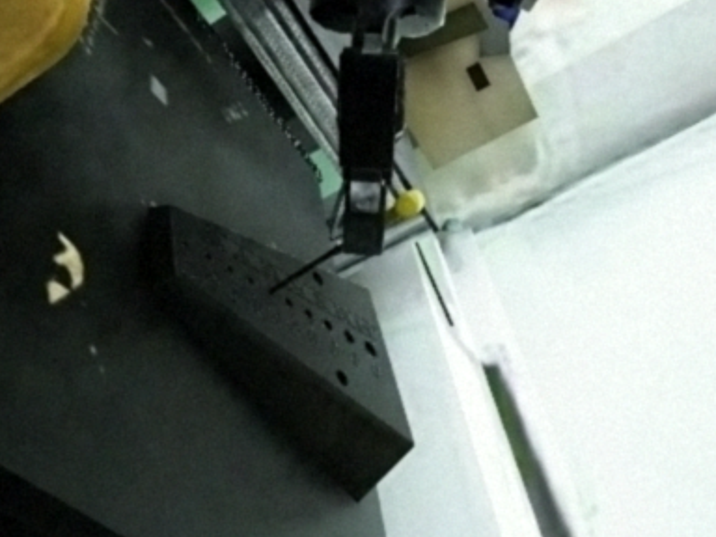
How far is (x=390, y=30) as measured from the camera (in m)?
0.39

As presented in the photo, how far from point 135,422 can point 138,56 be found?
0.906ft

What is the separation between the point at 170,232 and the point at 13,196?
3.81 inches

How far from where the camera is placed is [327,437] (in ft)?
1.50

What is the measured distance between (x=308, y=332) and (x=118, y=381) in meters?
0.15

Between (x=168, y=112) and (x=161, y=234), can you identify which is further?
(x=168, y=112)

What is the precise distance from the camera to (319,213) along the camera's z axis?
0.73 meters

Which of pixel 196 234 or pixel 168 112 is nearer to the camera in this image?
pixel 196 234

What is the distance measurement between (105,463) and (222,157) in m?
0.31

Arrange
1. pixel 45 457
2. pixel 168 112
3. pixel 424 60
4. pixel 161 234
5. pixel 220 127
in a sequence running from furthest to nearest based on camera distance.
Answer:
pixel 424 60 > pixel 220 127 > pixel 168 112 > pixel 161 234 > pixel 45 457

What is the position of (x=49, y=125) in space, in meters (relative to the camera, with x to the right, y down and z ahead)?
(-0.143, -0.066, 0.359)

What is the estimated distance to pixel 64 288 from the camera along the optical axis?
1.026 feet

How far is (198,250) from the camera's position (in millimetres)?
406

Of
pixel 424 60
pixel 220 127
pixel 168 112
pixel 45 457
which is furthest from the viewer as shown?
pixel 424 60

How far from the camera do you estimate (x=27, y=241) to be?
0.30 metres

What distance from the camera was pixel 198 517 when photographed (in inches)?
12.83

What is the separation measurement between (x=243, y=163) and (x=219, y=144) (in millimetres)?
35

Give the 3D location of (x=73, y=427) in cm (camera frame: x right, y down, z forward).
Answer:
(-10.2, 5.7, 28.0)

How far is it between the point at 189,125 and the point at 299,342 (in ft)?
0.60

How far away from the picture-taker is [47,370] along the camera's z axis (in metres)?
0.28

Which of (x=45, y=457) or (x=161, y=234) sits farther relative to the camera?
(x=161, y=234)

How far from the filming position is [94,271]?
1.109ft

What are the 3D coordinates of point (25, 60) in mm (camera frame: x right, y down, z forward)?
(-114, -71, 264)
